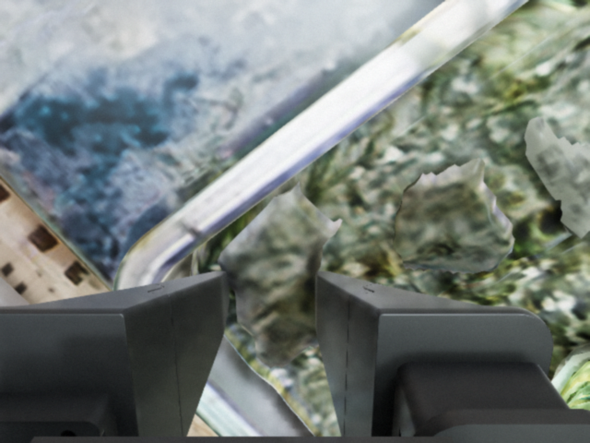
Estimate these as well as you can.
Operator: What's the range from the camera to the silver metal tray at [437, 41]? [metres] Return JSON.
Robot: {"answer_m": 0.156}
Operator: Is it more than 0.066 m from the camera to the seaweed scrap at [259, 260]? Return JSON.
Robot: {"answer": true}
Operator: The point at [121, 425] — depth? [metres] Return JSON.
Robot: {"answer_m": 0.092}
Operator: Quick one: depth of the point at [483, 218]? [metres] Return JSON.
Robot: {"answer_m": 0.179}
Operator: Is the point at [130, 285] in front of the point at [337, 223], as seen from the camera? Return JSON.
Robot: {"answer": false}
Operator: What distance separates the point at [548, 47] from the camera? [metres] Return JSON.
Robot: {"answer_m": 0.158}
Operator: Let me check the distance from the silver metal tray at [437, 41] to the seaweed scrap at [259, 260]. [metres] Return JSON.
Robot: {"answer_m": 0.083}
